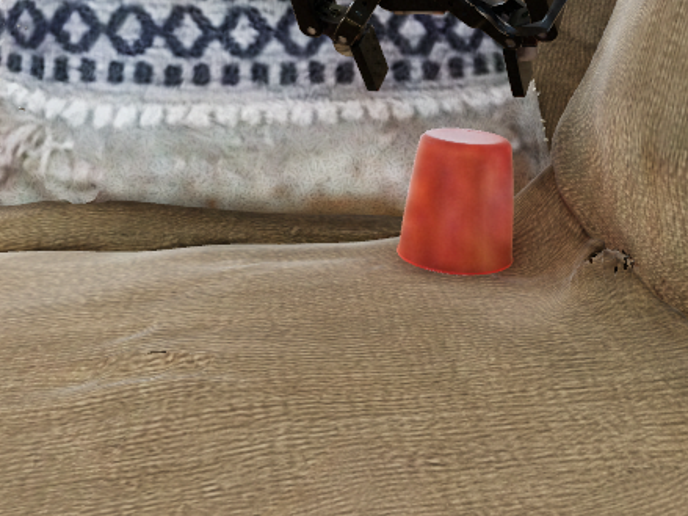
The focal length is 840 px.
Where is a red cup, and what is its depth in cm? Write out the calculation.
Position in the image: (459, 179)
Edge pixels: (453, 274), (458, 128)
Size in pixels = sqrt((458 - 453)^2 + (274 - 128)^2) = 146 px
Real size ≈ 9.7 cm
Distance from the camera = focal length * real size / size in pixels = 840 * 9.7 / 146 = 55.8 cm
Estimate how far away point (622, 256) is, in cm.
52.4
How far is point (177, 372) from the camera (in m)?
0.39
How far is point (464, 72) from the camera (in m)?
0.67
